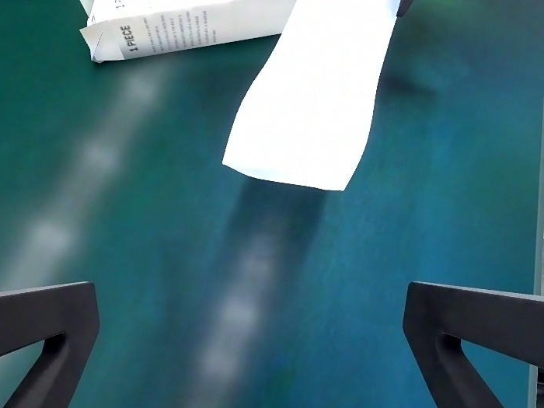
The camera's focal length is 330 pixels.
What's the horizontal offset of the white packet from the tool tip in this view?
2.3 cm right.
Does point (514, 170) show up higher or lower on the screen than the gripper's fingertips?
Higher.
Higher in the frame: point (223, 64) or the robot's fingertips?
Point (223, 64).
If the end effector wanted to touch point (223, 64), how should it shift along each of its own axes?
2.0 cm left; 9.7 cm up; 22.4 cm forward.
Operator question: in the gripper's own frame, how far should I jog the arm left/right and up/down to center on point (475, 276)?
15.4 cm right; 5.1 cm down.
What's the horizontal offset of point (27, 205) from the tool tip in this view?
15.5 cm left.
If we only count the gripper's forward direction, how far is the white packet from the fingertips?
6.1 cm.
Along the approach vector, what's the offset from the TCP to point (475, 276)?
12.8 cm.
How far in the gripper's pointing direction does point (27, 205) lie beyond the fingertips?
15.0 cm.
